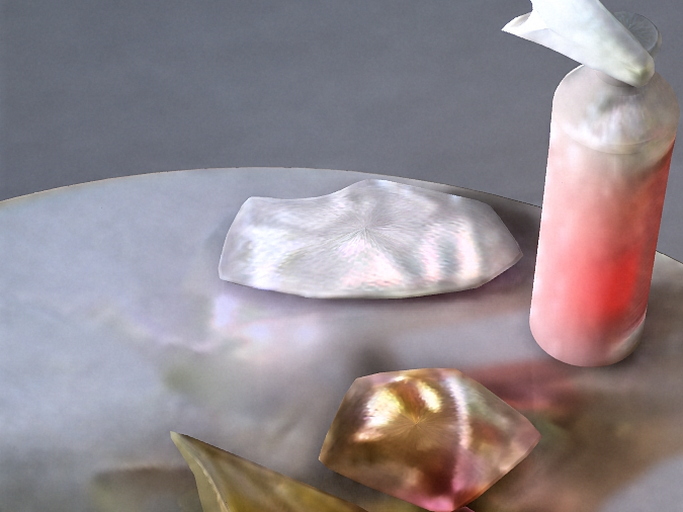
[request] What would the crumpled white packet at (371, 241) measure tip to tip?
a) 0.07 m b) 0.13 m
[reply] b
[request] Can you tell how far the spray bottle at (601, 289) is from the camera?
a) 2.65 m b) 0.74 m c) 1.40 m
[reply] c
